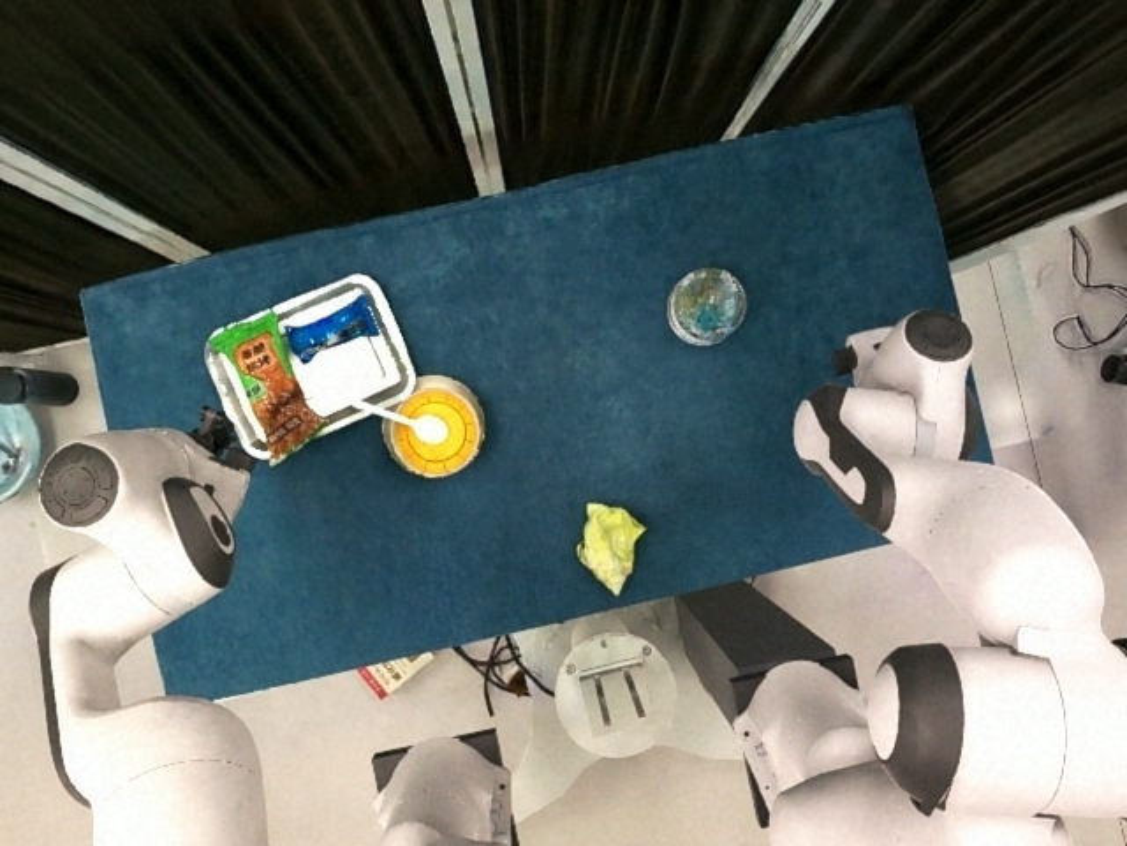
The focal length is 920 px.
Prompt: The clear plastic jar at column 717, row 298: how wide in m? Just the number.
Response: 0.10

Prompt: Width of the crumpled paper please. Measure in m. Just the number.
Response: 0.07

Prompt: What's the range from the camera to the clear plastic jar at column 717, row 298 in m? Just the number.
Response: 1.21

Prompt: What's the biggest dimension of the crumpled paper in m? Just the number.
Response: 0.10

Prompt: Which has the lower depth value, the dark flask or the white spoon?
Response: white spoon

